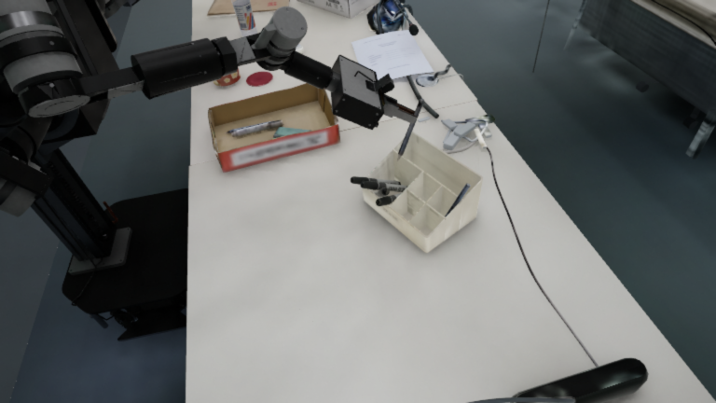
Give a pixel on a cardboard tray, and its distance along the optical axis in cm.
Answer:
(291, 109), 139.0 cm

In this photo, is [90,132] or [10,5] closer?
[10,5]

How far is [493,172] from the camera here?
1.123 m

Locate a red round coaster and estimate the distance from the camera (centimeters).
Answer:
(254, 82), 151.8 centimeters

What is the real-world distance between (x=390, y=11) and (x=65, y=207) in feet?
4.200

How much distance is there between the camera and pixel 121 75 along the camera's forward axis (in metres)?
0.615

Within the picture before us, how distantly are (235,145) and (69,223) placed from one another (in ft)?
2.069

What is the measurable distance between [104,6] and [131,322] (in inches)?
42.92

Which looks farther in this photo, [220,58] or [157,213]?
[157,213]

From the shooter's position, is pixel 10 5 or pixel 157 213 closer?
pixel 10 5

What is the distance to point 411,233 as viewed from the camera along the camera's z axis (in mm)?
982

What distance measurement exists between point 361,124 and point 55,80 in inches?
18.21

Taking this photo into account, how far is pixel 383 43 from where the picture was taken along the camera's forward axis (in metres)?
1.593

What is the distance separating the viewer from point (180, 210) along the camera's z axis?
5.808 ft

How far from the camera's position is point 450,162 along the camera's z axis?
1.012 metres

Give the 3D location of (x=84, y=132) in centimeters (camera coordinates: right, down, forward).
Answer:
(-67.6, -17.2, 112.9)

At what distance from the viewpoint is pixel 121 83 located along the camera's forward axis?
61.4 centimetres

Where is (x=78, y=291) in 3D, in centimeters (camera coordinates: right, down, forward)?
(-94.3, 30.4, 154.3)

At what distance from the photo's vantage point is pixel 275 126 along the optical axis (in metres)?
1.323
